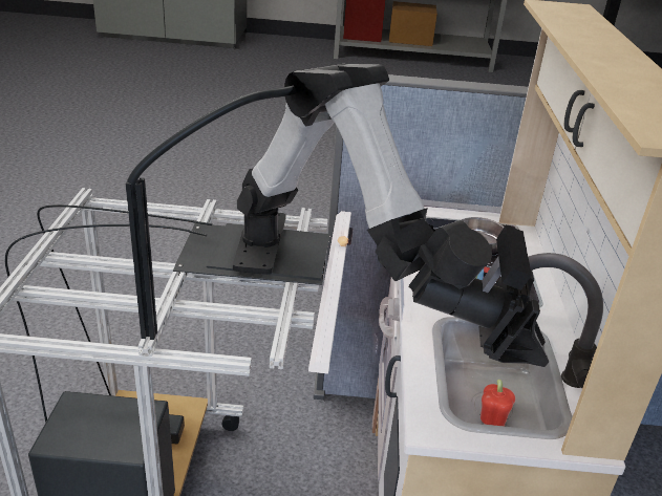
(1) closest to cam between the red pepper @ (x=500, y=396) and the point at (x=358, y=491)?
[A] the point at (x=358, y=491) [B] the red pepper @ (x=500, y=396)
Solution: [B] the red pepper @ (x=500, y=396)
(2) Do you think the point at (x=530, y=413) or the point at (x=111, y=248) is closer to the camera?
[A] the point at (x=111, y=248) [B] the point at (x=530, y=413)
Solution: [B] the point at (x=530, y=413)
(3) distance from camera to the point at (x=555, y=99)?
[A] 1.12m [B] 4.85m [C] 2.33m
Solution: [A] 1.12m
(4) The point at (x=417, y=480) and the point at (x=499, y=200): which is further from the camera?
[A] the point at (x=417, y=480) [B] the point at (x=499, y=200)
Solution: [B] the point at (x=499, y=200)
(5) Between the point at (x=358, y=491) and the red pepper @ (x=500, y=396), how far is it?
[A] 1.49m [B] 1.04m [C] 0.73m
Solution: [C] 0.73m
